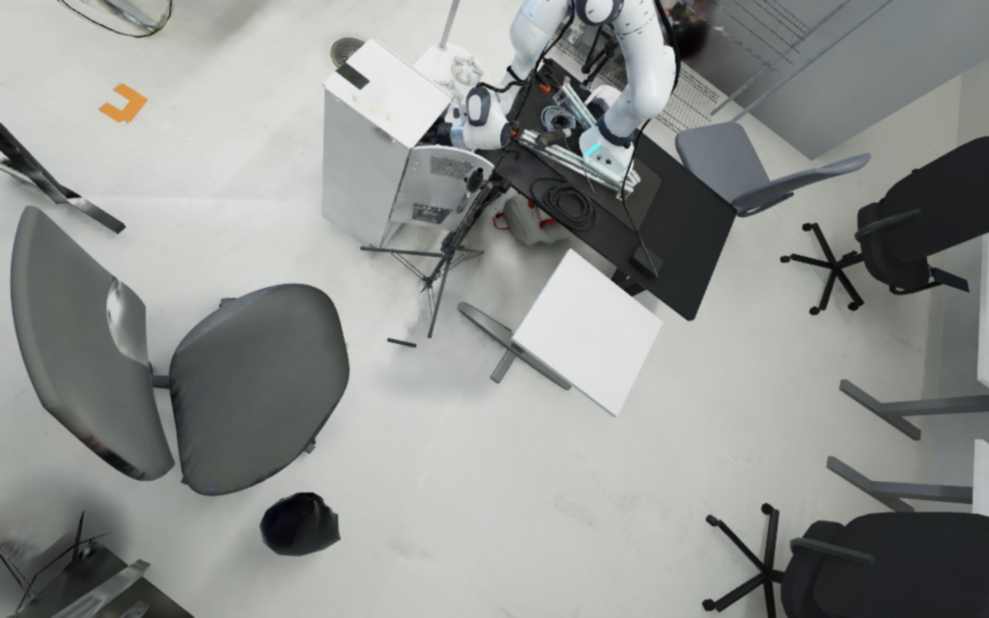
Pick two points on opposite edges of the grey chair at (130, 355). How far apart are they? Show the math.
True size ≈ 79.8 cm
Endpoints: (13, 322), (332, 413)
Size in the image = √((332 - 13)² + (413 - 322)²) = 332 px
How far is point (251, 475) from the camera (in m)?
1.341
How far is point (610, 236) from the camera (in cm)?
173.6
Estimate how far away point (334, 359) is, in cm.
149.9
